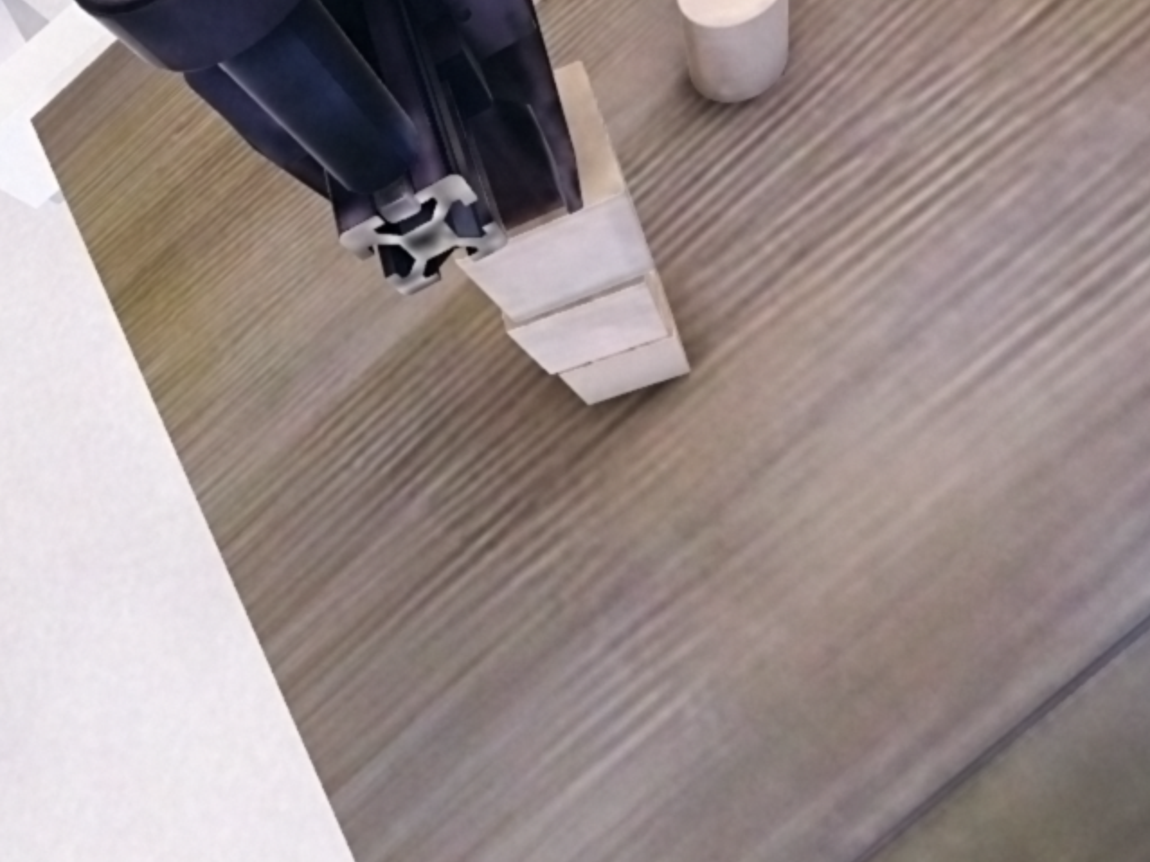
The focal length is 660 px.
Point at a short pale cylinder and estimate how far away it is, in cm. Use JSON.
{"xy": [717, 9], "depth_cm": 17.5}
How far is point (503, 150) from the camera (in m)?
0.087
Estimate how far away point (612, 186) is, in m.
0.103
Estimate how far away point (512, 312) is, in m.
0.128
